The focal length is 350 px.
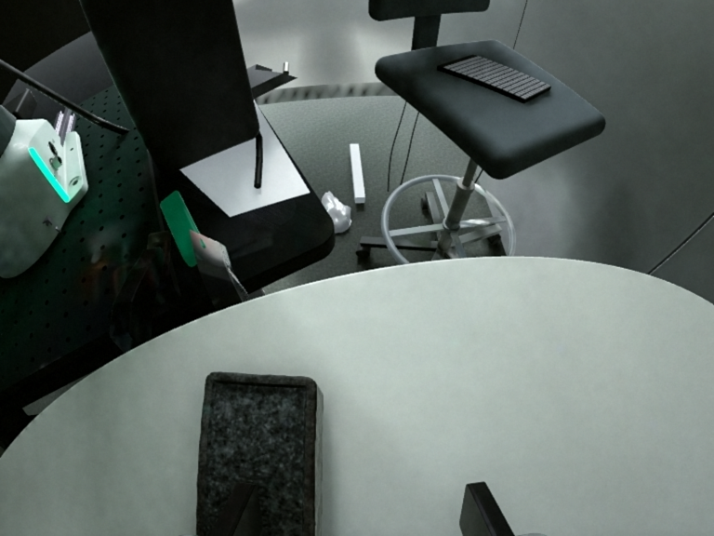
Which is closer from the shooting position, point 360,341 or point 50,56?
point 360,341

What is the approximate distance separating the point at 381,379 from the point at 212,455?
8.7 centimetres

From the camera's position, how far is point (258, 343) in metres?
0.174

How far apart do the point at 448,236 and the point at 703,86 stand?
0.940 m

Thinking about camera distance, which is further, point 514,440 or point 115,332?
point 115,332

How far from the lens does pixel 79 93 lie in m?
0.456

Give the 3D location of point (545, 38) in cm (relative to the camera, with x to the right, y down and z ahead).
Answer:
(64.1, -78.0, 89.2)

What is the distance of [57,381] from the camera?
0.220 m

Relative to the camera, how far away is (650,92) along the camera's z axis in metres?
0.542

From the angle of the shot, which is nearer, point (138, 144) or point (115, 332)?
point (115, 332)

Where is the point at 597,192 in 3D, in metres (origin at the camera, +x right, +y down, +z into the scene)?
(0.689, -0.217, 0.824)

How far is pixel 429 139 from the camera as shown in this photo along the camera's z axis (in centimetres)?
184.9

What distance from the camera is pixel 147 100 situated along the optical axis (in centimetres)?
24.0

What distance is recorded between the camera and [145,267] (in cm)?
22.0

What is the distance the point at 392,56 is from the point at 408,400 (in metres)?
0.802

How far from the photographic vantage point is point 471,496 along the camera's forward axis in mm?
93

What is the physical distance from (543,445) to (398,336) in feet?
0.320
